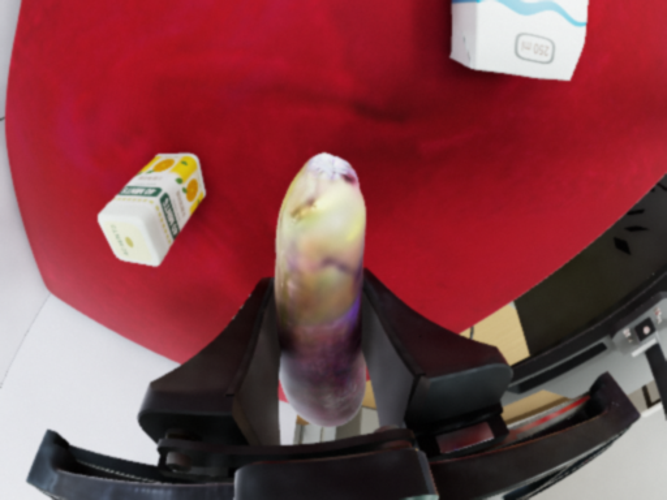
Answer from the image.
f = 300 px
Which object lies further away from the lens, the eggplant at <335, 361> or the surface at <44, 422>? Of the eggplant at <335, 361> and the surface at <44, 422>, the one with the larger depth is the surface at <44, 422>.
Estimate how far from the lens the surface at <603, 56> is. The distance from the camera to the surface at <603, 56> is 11.4cm.
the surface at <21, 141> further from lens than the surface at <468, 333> No.
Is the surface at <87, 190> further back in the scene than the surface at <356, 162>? Yes.
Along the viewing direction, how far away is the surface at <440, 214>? The surface at <440, 214> is at a depth of 22.4cm.
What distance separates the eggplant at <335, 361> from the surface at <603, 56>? The eggplant at <335, 361> and the surface at <603, 56> are 24.9cm apart.
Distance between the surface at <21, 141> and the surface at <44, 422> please In the real scene, the surface at <21, 141> and the surface at <44, 422> are separated by 47.1cm, point to point.
